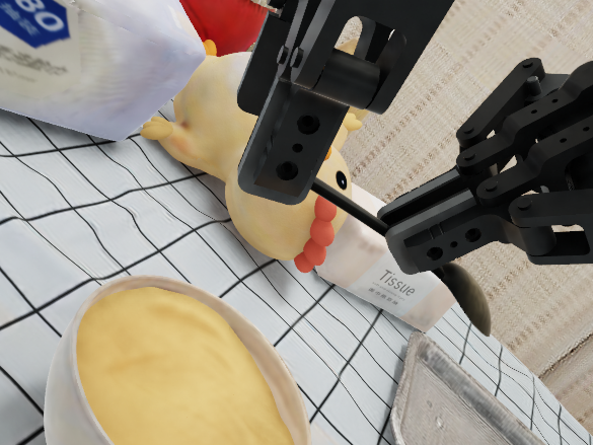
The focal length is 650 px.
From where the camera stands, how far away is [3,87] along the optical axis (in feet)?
1.316

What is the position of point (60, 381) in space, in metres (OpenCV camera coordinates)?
(-0.083, 0.056, 0.243)

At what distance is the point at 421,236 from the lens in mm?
243

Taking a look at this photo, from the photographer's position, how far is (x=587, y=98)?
0.789 ft

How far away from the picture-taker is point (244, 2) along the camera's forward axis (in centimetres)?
59.3

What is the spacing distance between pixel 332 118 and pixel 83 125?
31.5cm

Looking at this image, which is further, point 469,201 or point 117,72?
point 117,72

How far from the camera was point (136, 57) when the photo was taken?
0.423 m

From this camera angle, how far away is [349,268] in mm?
549

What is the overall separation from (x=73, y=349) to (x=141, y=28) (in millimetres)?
235

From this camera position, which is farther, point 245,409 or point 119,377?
point 245,409

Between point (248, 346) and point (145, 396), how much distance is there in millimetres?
73

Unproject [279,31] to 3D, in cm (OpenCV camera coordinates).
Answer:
(-0.6, -6.8, 23.3)

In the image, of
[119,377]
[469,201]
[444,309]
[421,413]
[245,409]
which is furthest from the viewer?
[444,309]

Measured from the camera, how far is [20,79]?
401 mm

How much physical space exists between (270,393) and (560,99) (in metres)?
0.191

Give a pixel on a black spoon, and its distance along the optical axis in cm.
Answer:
[466, 297], 26.4 cm

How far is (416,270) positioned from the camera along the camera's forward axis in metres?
0.256
